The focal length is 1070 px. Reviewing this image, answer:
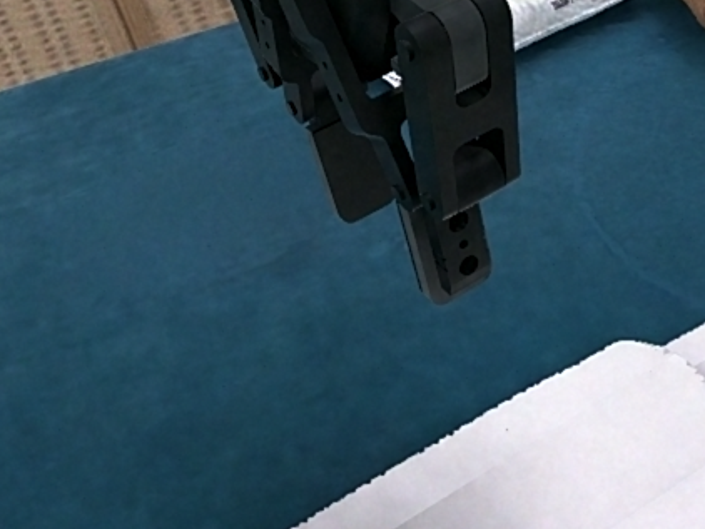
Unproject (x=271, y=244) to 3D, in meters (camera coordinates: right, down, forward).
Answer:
(-0.043, -0.011, 0.580)

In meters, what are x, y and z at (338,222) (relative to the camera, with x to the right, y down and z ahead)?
(-0.007, -0.023, 0.580)

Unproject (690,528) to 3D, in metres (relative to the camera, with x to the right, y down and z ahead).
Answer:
(0.114, 0.089, 0.357)

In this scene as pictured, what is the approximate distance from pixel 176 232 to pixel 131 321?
73 millimetres

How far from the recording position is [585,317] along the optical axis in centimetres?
47.5

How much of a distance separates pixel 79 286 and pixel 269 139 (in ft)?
0.495

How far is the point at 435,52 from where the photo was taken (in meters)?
0.229

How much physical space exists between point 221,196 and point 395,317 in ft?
0.555

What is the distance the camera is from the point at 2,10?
142.3cm

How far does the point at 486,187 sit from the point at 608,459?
6.11 inches

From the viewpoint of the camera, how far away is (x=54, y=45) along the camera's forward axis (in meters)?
1.457

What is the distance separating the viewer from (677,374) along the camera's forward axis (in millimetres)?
397

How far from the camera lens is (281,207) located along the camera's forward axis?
1.987 ft

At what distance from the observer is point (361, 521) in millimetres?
388

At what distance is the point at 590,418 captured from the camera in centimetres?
39.1

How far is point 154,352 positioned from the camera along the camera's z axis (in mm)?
533
